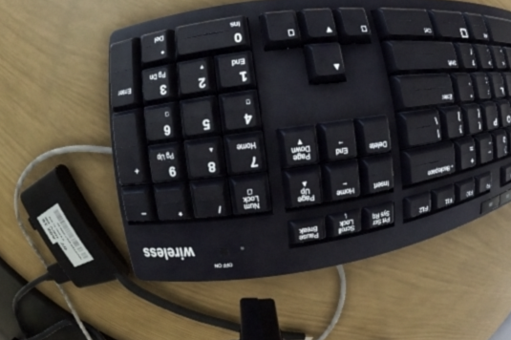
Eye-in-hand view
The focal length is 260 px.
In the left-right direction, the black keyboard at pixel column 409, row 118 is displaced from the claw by 7.5 cm right.
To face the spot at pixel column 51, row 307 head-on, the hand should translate 19.6 cm left and 8.5 cm down.
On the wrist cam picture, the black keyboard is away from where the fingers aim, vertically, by 8.7 cm up.
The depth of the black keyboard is 10.8 cm.
